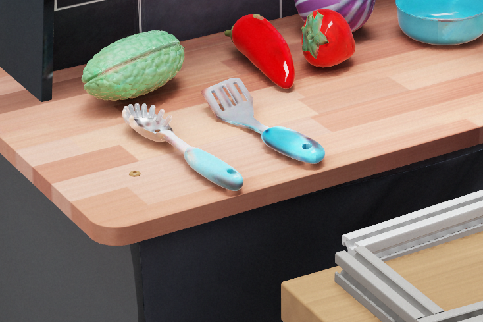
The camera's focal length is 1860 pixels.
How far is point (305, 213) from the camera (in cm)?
123.5
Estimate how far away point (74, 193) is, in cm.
118.8
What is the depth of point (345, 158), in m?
1.235
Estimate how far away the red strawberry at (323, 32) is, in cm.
135.6
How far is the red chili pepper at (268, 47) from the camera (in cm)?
134.8
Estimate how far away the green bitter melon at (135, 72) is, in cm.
133.3
